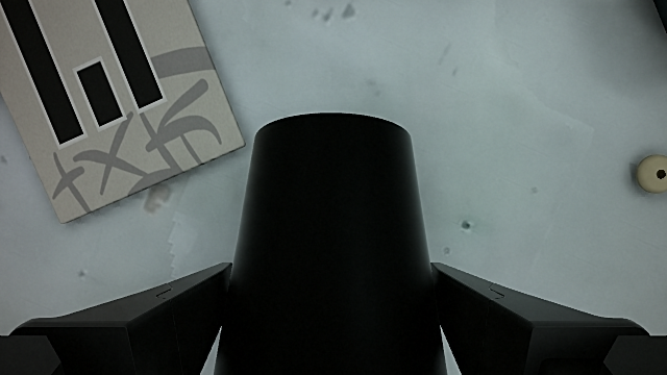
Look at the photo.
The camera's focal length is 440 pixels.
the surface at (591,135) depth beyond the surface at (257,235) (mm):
68
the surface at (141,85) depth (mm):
207
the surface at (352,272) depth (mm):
131
